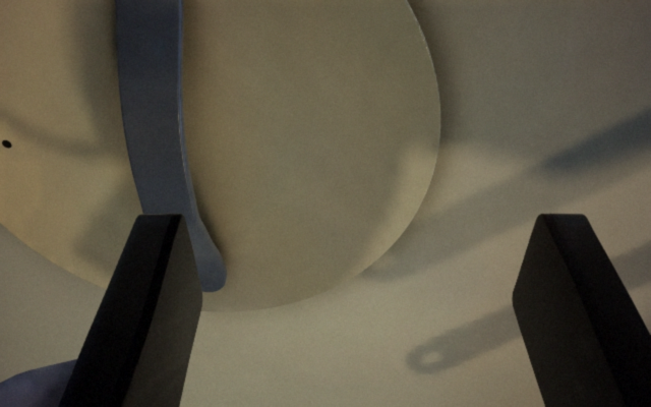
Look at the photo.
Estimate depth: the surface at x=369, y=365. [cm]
33.1

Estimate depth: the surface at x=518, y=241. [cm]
26.2

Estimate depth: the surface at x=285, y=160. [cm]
22.7

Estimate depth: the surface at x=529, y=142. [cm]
22.9

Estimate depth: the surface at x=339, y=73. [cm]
20.3

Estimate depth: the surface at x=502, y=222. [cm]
25.5

